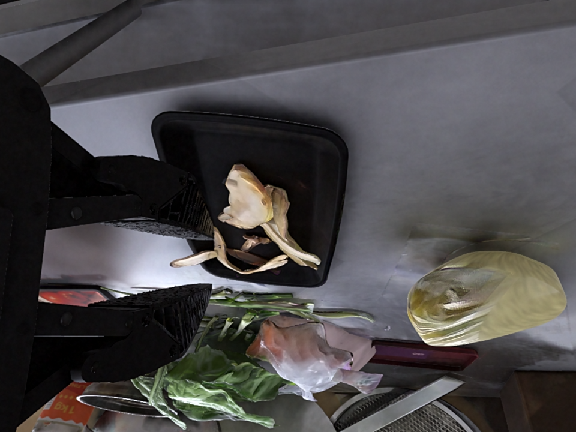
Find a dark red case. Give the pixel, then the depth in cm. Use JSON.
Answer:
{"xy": [462, 361], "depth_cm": 52.0}

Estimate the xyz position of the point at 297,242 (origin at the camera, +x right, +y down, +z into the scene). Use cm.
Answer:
(1.2, 2.8, 34.0)

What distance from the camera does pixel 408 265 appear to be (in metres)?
0.347

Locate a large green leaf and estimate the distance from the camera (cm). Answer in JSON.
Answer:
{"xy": [190, 398], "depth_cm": 50.5}

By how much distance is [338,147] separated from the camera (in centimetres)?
22.6

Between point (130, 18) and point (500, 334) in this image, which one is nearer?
point (500, 334)

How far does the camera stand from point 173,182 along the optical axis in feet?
0.480

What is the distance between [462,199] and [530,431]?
0.463 meters

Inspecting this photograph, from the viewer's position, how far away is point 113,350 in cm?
11.2

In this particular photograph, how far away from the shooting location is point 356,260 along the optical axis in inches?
13.96

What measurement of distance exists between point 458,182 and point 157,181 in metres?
0.223

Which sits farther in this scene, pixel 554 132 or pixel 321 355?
pixel 321 355

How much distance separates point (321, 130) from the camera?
0.218 metres

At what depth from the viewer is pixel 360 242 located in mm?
330

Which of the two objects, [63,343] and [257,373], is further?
[257,373]

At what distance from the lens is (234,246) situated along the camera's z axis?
0.363 metres

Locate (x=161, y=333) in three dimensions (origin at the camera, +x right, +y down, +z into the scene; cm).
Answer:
(-4.9, 4.7, 13.7)

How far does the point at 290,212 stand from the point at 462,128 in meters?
0.160

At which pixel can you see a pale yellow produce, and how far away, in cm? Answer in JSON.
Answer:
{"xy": [500, 291], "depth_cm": 28.0}

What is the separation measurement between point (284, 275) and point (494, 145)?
0.246m
